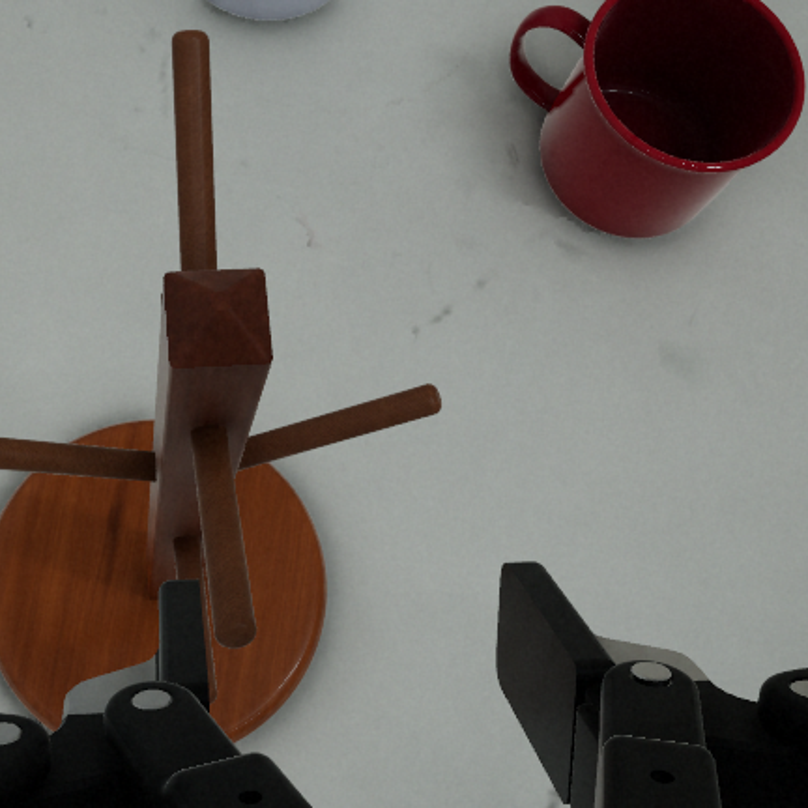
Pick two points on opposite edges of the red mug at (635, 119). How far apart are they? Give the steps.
Physical size ~ 11.5 cm
Edge pixels: (544, 119), (798, 119)
Size in pixels = 798 - 544 = 254 px
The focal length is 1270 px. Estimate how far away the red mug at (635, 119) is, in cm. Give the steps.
Distance from the camera = focal length * physical size / size in pixels = 1270 * 11.5 / 254 = 57.5 cm
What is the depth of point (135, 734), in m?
0.150
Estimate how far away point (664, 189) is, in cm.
57.6
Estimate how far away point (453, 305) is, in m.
0.613
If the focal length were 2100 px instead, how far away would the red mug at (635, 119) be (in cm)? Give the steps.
Distance from the camera = focal length * physical size / size in pixels = 2100 * 11.5 / 254 = 95.1 cm
